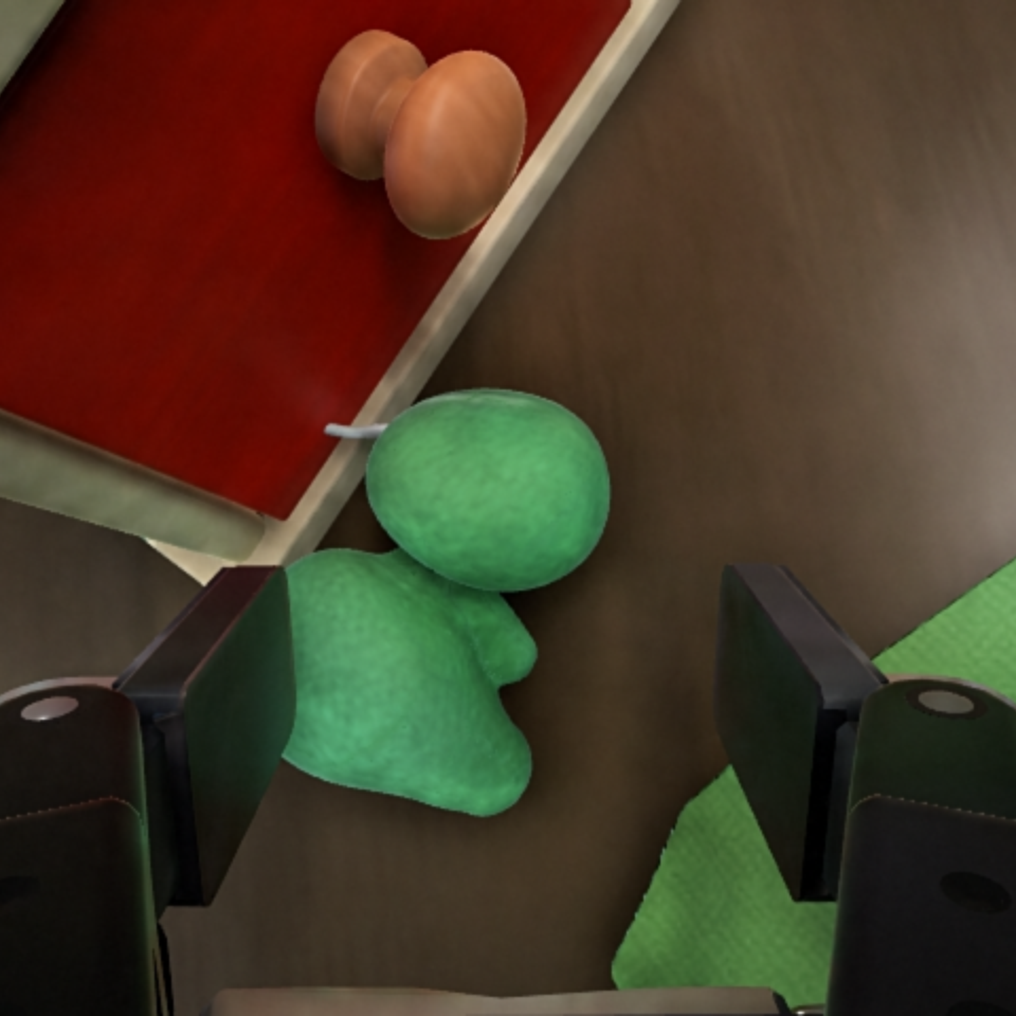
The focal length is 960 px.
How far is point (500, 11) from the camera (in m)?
0.140
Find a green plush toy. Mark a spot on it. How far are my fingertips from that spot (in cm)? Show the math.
Where the fingertips would meet: at (507, 631), depth ≈ 12.3 cm
Green plush toy: at (479, 481), depth ≈ 13.6 cm
Ahead = object depth − fingertip depth = 13.6 − 12.3 = 1.3 cm
Right of the fingertips ≈ -0.4 cm
Down from the fingertips ≈ -2.0 cm
Straight-line distance = √(ahead² + right² + down²) = √(1.3² + (-0.4)² + (-2.0)²) = 2.4 cm
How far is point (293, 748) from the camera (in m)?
0.141
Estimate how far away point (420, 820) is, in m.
0.160
